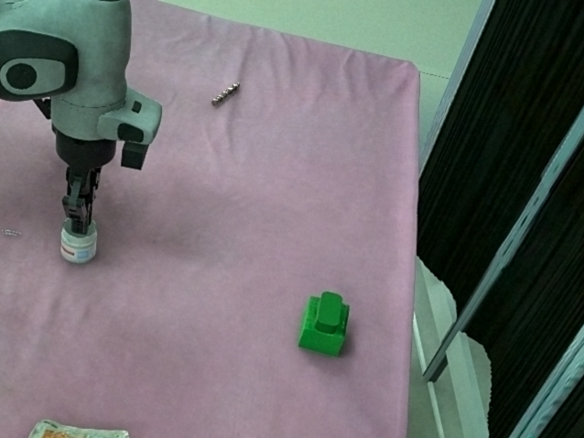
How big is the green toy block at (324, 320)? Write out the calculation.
True size ~ 8.0 cm
Opposite edges: (317, 351), (332, 292)
Size in pixels = sqrt((332 - 317)**2 + (351 - 292)**2) = 61 px
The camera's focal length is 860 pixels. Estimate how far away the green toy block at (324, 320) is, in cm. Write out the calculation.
Depth = focal length * true size / size in pixels = 860 * 8.0 / 61 = 112.8 cm
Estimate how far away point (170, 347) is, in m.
1.098
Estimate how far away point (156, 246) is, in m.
1.226
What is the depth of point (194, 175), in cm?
134.8
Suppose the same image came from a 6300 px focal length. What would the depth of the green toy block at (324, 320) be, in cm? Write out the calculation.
Depth = focal length * true size / size in pixels = 6300 * 8.0 / 61 = 826.2 cm
